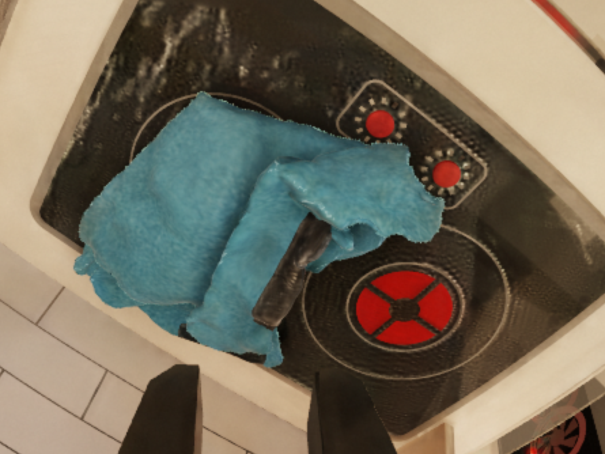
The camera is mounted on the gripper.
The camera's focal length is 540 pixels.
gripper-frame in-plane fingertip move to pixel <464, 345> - 12.0 centimeters to the right, 9.1 centimeters down
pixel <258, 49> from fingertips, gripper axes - 0.5 centimeters to the right, 5.7 centimeters up, 12.6 centimeters forward
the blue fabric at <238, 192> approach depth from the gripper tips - 9.8 centimeters
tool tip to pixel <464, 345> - 18.1 centimeters
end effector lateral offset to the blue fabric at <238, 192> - 0.4 centimeters to the left
